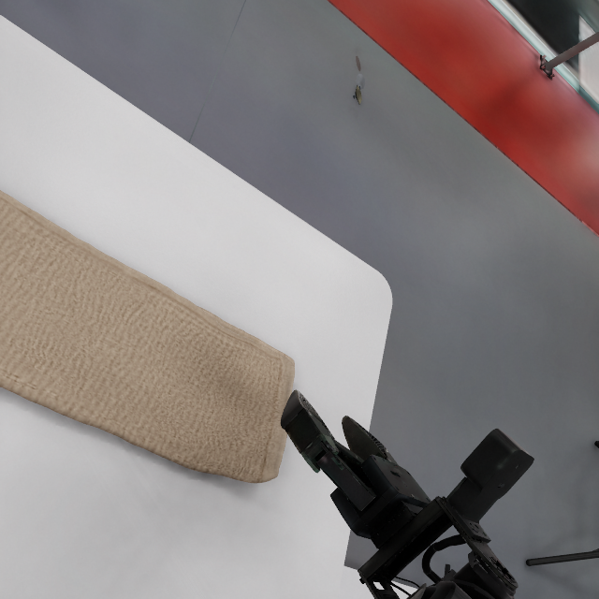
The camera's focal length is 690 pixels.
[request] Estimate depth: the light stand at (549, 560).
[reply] approximately 2205 millimeters
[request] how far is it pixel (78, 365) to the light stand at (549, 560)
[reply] approximately 2009 millimeters
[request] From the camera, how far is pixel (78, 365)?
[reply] approximately 655 millimeters
